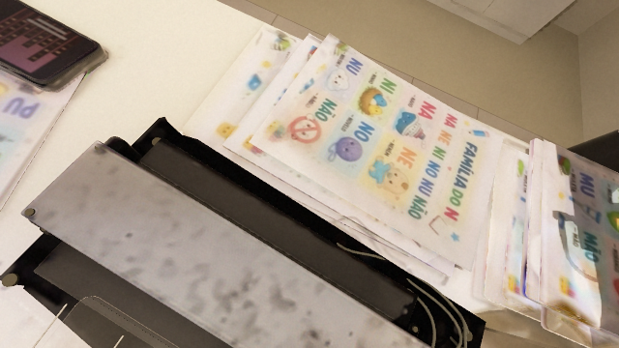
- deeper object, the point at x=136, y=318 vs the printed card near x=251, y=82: printed card near x=251, y=82
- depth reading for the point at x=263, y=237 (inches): 8.7
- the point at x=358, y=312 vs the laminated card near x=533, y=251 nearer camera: point at x=358, y=312
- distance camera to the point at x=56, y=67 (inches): 10.7
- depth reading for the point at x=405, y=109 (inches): 13.8
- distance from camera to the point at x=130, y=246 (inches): 6.5
